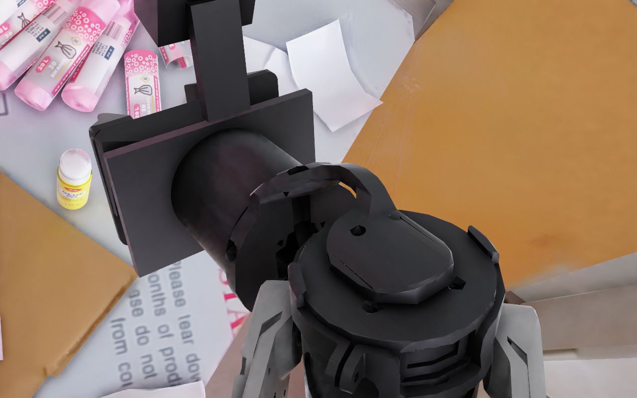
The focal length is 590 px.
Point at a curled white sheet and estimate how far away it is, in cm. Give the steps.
Position in the image: (334, 104)
Edges: (307, 33), (354, 119)
Span in pixels = sqrt((354 - 307)^2 + (119 - 33)^2) = 98 px
True span: about 10.4 cm
Distance = focal length * true span / span in pixels = 590 * 10.4 / 98 = 62.6 cm
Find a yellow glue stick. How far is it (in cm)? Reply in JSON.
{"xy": [76, 180], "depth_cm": 44.1}
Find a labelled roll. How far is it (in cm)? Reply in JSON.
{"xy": [84, 92], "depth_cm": 51.7}
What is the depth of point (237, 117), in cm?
27.0
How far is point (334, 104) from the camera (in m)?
0.638
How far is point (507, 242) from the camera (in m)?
0.972
